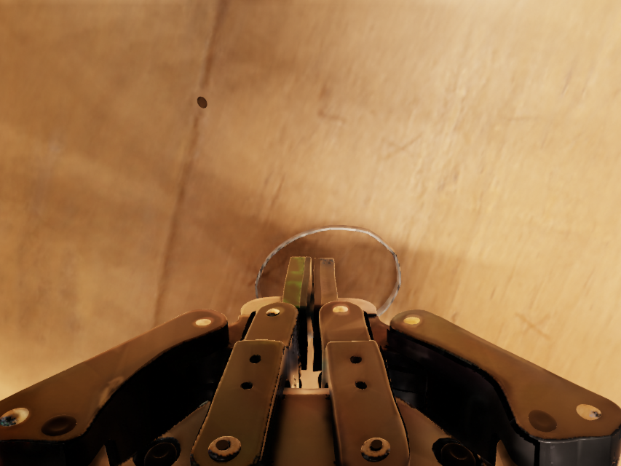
the depth at the thin band at (257, 285)? Answer in inches. Round it. Digits only.
=> 8
what is distance of the point at (64, 67) to the camera
Answer in inches. Round it. Digits only.
=> 7
Who's closer to the camera, the point at (252, 225) or the point at (70, 398)?
=> point at (70, 398)
How far is the point at (429, 81) located from the thin band at (257, 285)? Answer in inches. Round it. Digits only.
=> 4
Report the point-to-point distance between the point at (260, 188) and the point at (565, 107). Answer in inches. Round it. Digits only.
=> 4
Can you estimate how far the point at (494, 10) is from the point at (64, 67)? Answer in inches. Round it. Digits only.
=> 6
Say whether the point at (494, 10) is located less than 5 inches from the camera that shot this.
=> no
I'd like the distance from the camera to the point at (429, 81). Answer in inches. Round it. Digits only.
=> 7
